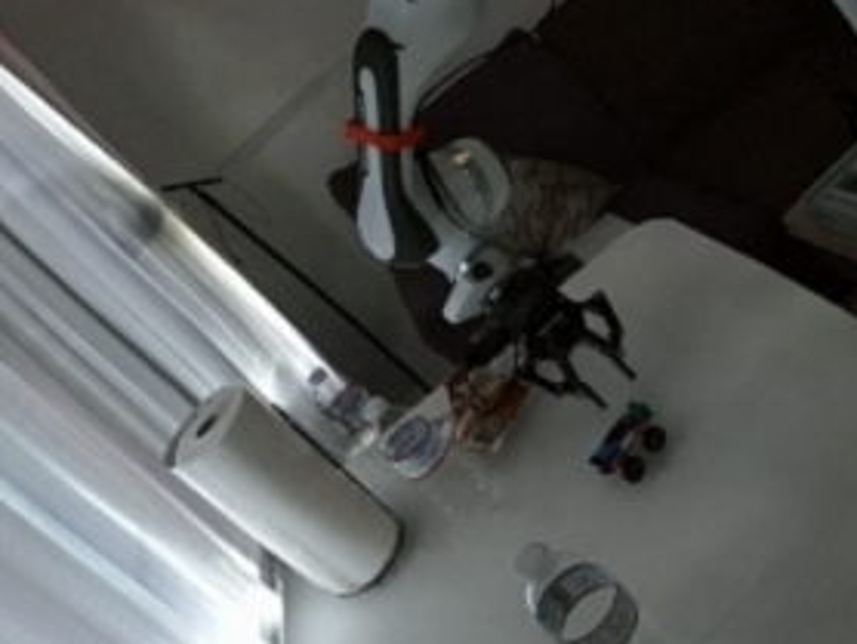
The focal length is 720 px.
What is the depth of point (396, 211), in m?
0.689
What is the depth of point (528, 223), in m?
1.778
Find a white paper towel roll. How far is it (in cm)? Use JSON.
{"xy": [352, 534], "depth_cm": 86.0}
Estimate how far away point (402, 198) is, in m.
0.683
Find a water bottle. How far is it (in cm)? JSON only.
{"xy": [460, 482], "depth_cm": 80.8}
